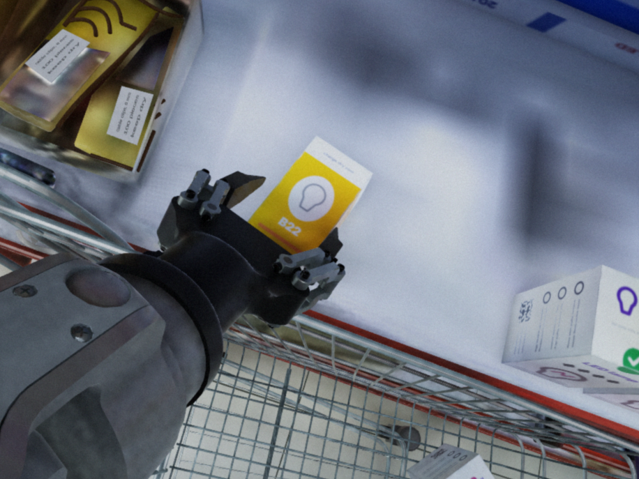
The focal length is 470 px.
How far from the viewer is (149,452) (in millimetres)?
141

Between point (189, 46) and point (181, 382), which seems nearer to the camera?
point (181, 382)

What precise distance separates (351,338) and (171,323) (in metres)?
0.20

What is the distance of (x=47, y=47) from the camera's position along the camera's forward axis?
0.40 meters

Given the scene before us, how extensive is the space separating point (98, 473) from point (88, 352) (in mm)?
51

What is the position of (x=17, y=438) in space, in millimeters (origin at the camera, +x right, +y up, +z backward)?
(-56, -37, -88)

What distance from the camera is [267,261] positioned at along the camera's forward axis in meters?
0.26

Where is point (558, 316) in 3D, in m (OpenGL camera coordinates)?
(0.182, -0.058, -0.354)

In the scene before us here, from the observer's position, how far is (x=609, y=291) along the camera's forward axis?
1.045ft

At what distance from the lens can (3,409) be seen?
9.0 cm

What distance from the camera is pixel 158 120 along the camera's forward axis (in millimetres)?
413

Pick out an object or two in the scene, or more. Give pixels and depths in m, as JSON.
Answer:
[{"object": "white box", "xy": [600, 333], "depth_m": 0.308}, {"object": "wire shopping cart", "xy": [402, 438], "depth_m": 0.641}, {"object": "yellow packet", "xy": [124, 17], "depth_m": 0.427}]

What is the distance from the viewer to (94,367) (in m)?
0.11

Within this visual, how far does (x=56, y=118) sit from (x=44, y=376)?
357 mm

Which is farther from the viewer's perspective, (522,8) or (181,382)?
(522,8)

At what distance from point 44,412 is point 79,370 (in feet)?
0.03

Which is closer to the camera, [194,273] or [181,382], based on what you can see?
[181,382]

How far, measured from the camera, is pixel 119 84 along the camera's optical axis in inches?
15.70
